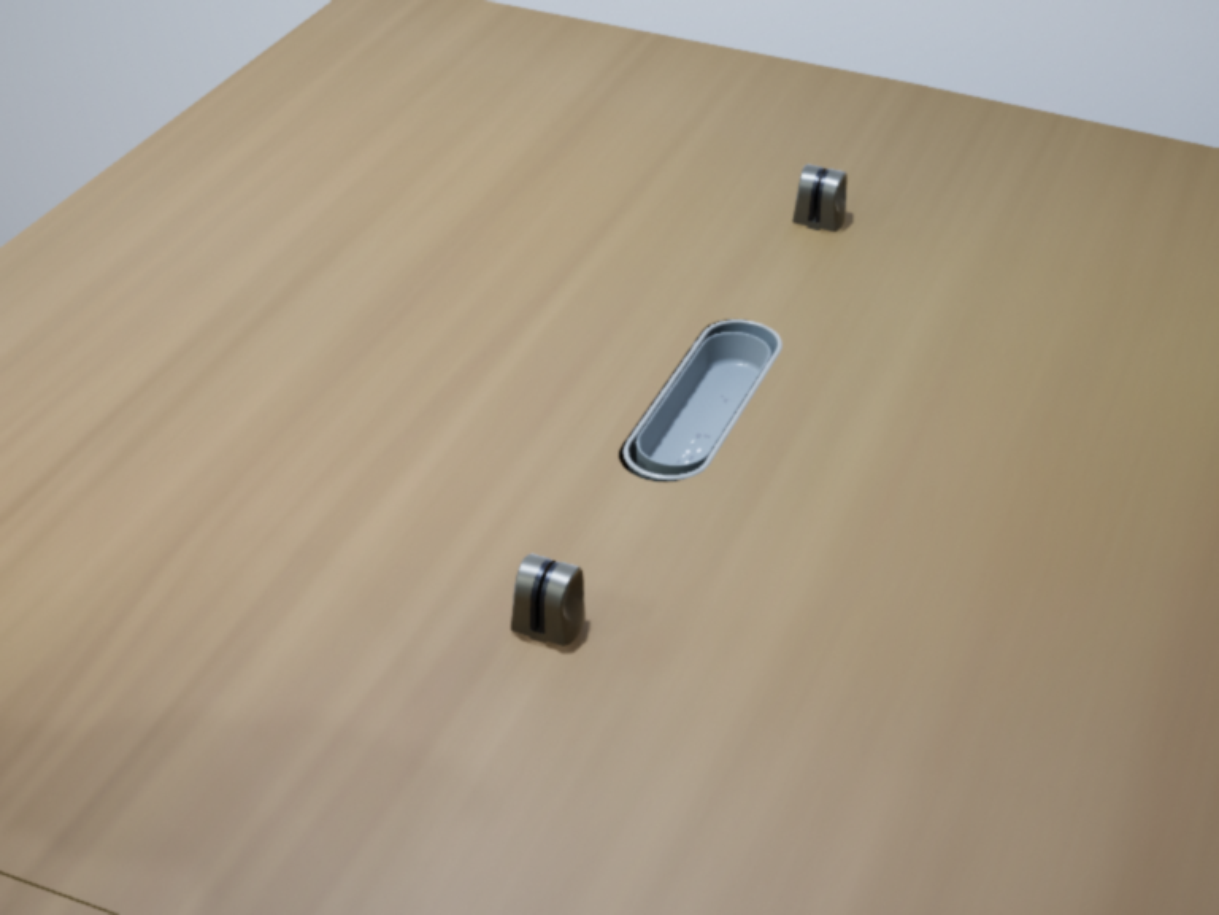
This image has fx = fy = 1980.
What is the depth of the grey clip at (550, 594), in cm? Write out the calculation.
Real size ~ 5.4 cm
Endpoints: (539, 641), (559, 562)
Apparent size = sqrt((559 - 539)**2 + (641 - 562)**2) = 81 px
Distance = focal length * real size / apparent size = 1980 * 5.4 / 81 = 132.0 cm
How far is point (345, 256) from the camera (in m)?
1.63
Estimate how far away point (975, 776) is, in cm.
117.5
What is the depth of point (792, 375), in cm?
151.1
